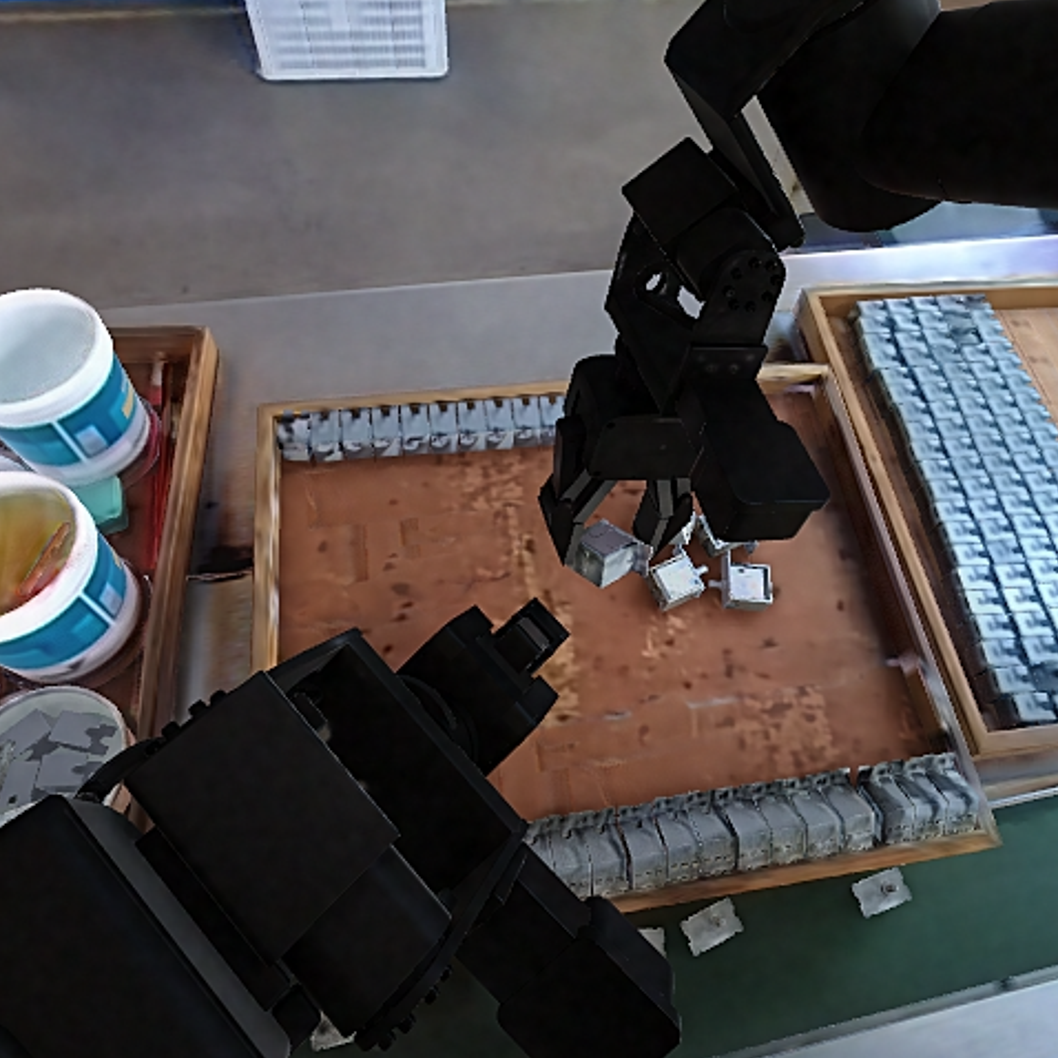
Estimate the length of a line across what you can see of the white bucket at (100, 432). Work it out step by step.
Actual size ≈ 12.0 cm
Edges: (5, 442), (110, 337)
Size in the image = sqrt((110 - 5)^2 + (442 - 337)^2) = 148 px
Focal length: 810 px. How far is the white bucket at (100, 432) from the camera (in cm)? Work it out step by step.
Depth = focal length * actual size / size in the image = 810 * 12.0 / 148 = 65.7 cm
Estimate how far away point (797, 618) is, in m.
0.649
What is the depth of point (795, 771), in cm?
59.1
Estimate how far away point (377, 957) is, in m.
0.209
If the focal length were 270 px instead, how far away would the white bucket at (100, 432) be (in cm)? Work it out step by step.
Depth = focal length * actual size / size in the image = 270 * 12.0 / 148 = 21.9 cm
